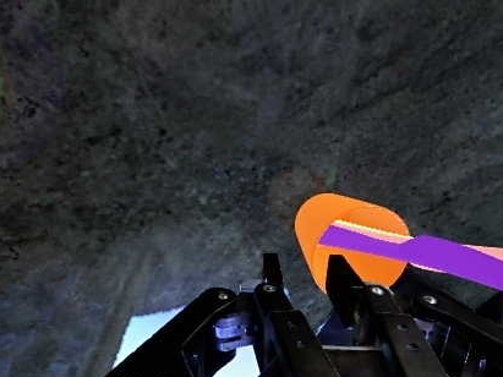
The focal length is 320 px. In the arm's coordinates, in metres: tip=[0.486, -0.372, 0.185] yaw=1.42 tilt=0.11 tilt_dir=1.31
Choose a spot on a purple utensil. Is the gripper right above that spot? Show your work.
Purple utensil: at (471, 267)
Going straight down, the gripper lands at: (260, 205)
Offset right in the image ≈ 0.108 m
Offset up in the image ≈ -0.003 m
Image right, in the arm's axes = (cos(yaw), sin(yaw)) = (cos(1.42), sin(1.42)) = (0.150, 0.989)
Image up, in the arm's axes = (-sin(yaw), cos(yaw)) = (-0.989, 0.150)
Move = offset right × image right + offset up × image up = 0.108 × (0.150, 0.989) + (-0.003) × (-0.989, 0.150) = (0.019, 0.106) m
New position = tip + move = (0.486, -0.372) + (0.019, 0.106) = (0.505, -0.266) m
Distance to move = √(0.019² + 0.106²) = 0.108 m
Lined up (within 0.02 m)? 0.108 ≥ 0.02, so no
